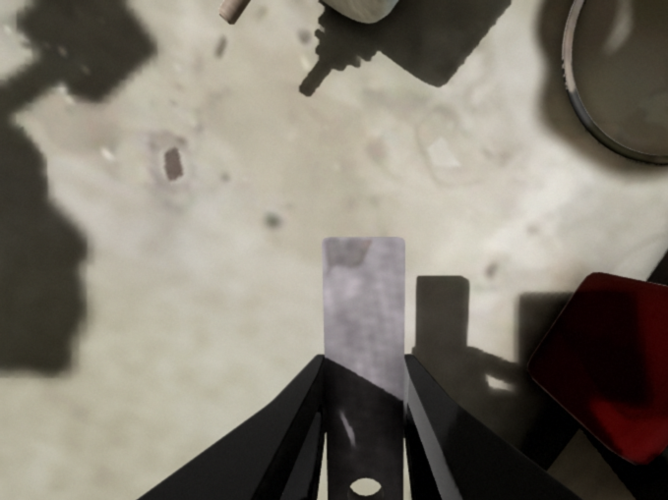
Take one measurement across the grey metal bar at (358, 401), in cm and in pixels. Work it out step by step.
Physical size ≈ 2.4 cm
Opposite edges: (325, 401), (403, 401)
Apparent size = 403 - 325 = 78 px
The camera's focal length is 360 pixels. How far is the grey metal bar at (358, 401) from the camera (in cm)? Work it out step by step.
Distance from the camera = focal length * physical size / apparent size = 360 * 2.4 / 78 = 11.1 cm
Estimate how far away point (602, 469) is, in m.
0.144
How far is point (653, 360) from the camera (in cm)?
12.6
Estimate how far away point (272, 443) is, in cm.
6.3
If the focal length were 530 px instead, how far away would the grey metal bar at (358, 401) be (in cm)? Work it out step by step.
Distance from the camera = focal length * physical size / apparent size = 530 * 2.4 / 78 = 16.3 cm
